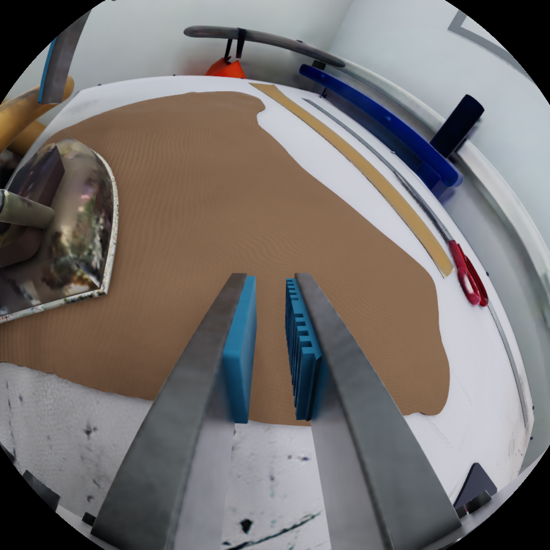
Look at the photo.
Q1. Work out whether the long tan strip seen at (367, 167) or the red handled scissors seen at (475, 286) is the more distant one.
A1. The long tan strip

Q2. Seen from the camera, which is farther off, the iron seen at (40, 207) or the long metal ruler seen at (493, 316)?
A2. The long metal ruler

Q3. Which is nearest the camera out of the spot at (422, 275) and the spot at (100, 324)?
A3. The spot at (100, 324)

Q4. nearer the camera? the spot at (444, 349) or the spot at (62, 357)
A4. The spot at (62, 357)

Q5. Verify: the spot at (165, 156) has smaller depth from the camera than the spot at (225, 84).
A5. Yes

Q6. In this picture, how far from the camera is the spot at (433, 310)? Use centimetres.
A6. 19.3 centimeters

